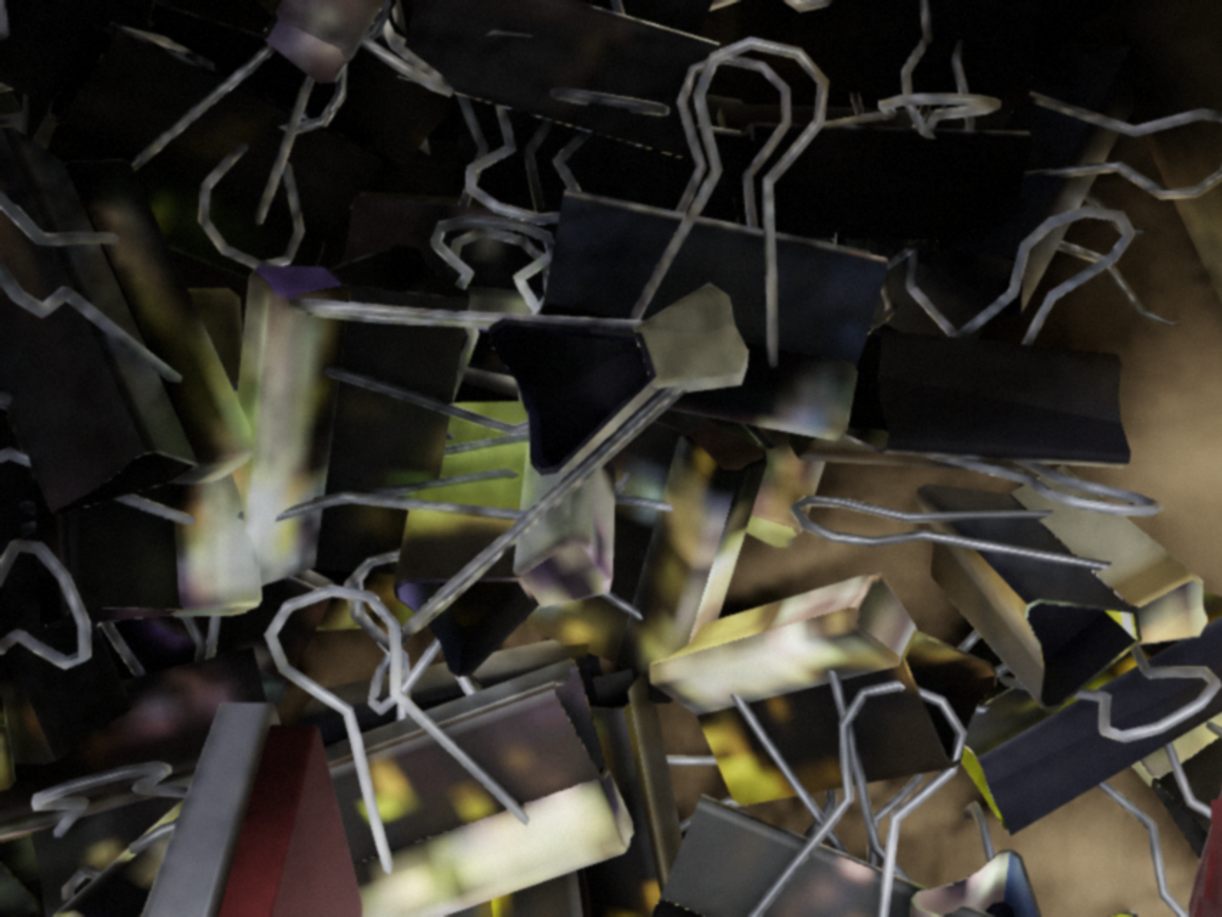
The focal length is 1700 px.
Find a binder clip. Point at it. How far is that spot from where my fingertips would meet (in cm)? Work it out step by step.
Where the fingertips would meet: at (771, 816), depth: about 11.8 cm
Binder clip: at (791, 313), depth: about 21.6 cm
Ahead = object depth - fingertip depth = 21.6 - 11.8 = 9.8 cm
Right of the fingertips: about 0.5 cm
Down from the fingertips: about -4.3 cm
Straight-line distance = sqrt(ahead^2 + right^2 + down^2) = sqrt(9.8^2 + 0.5^2 + (-4.3)^2) = 10.7 cm
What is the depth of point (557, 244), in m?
0.210
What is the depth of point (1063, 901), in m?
0.247
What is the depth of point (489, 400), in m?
0.244
